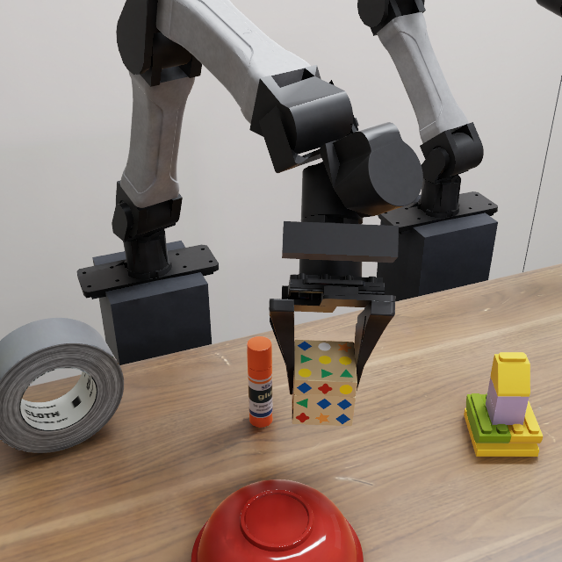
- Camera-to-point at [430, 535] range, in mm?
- about 695 mm
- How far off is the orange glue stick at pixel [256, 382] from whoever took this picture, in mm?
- about 783 mm
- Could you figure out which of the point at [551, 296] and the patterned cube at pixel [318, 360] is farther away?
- the point at [551, 296]
